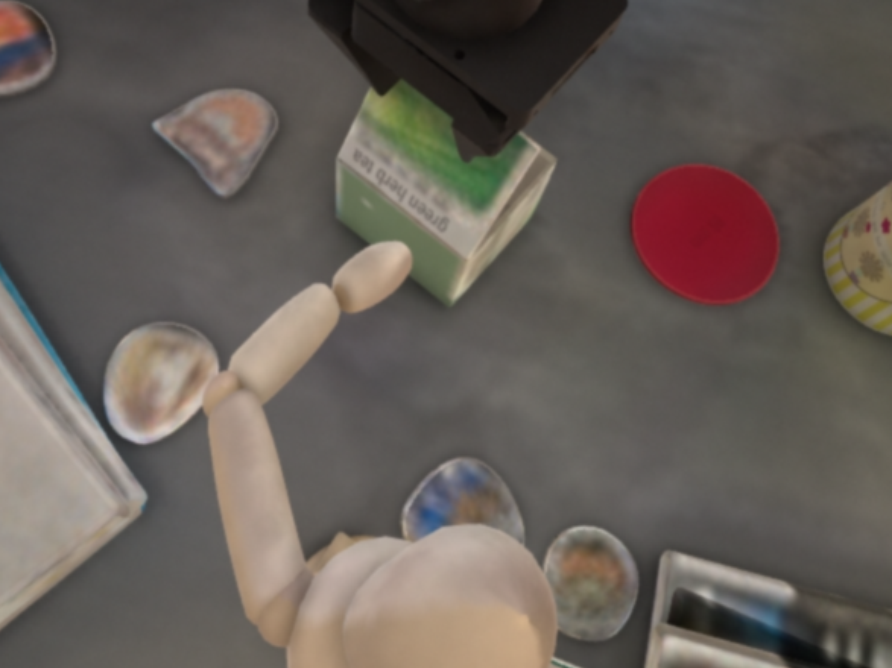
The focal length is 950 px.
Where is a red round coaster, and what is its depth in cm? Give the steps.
Location: (692, 205)
Endpoints: (650, 180), (759, 288)
Size in the image = √((759 − 650)² + (288 − 180)²) = 153 px
Actual size ≈ 8.8 cm
Distance from the camera = focal length × actual size ÷ size in the image = 950 × 8.8 ÷ 153 = 54.6 cm
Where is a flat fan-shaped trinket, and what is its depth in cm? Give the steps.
Location: (210, 132)
Endpoints: (190, 162), (258, 95)
Size in the image = √((258 − 190)² + (162 − 95)²) = 95 px
Actual size ≈ 5.8 cm
Distance from the camera = focal length × actual size ÷ size in the image = 950 × 5.8 ÷ 95 = 58.0 cm
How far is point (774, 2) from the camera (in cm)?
62.0
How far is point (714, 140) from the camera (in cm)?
58.0
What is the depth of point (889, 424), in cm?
52.3
